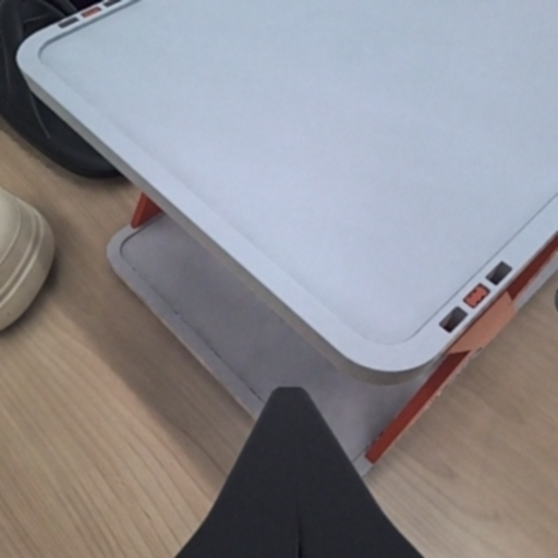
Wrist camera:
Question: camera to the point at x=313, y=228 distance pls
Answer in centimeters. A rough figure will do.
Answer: 20 centimeters.

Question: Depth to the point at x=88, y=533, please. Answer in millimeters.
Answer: 299 millimeters.

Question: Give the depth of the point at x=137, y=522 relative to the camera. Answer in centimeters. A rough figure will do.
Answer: 30 centimeters.

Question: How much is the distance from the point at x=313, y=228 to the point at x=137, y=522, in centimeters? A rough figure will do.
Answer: 21 centimeters.

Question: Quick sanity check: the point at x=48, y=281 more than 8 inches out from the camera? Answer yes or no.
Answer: Yes.

